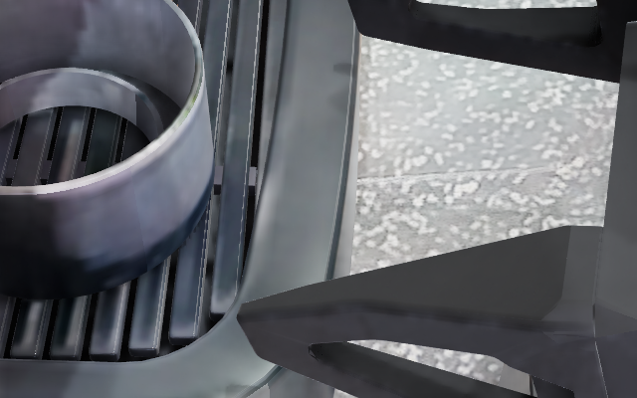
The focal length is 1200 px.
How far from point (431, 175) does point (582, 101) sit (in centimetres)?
26.0

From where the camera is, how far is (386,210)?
60.87 inches

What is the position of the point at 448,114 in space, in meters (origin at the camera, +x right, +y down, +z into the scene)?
(0.179, -0.116, 1.656)

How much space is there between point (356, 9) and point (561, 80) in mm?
1449

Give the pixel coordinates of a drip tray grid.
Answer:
[238, 150]

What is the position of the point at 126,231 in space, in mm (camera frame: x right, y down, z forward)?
(-42, 7, 260)

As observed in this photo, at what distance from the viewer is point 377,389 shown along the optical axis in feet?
0.758

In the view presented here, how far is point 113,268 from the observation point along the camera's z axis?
0.875 feet

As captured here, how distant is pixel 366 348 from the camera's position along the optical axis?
0.769 ft

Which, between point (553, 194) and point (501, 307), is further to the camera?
point (553, 194)

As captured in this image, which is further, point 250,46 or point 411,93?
point 411,93

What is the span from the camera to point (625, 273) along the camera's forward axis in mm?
181

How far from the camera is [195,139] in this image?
266 millimetres

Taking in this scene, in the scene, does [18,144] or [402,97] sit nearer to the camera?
[18,144]

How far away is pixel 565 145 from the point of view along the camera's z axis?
162.3cm

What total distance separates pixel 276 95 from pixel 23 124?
0.088 m

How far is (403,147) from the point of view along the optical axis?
5.300 ft

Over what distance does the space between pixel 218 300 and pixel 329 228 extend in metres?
0.032
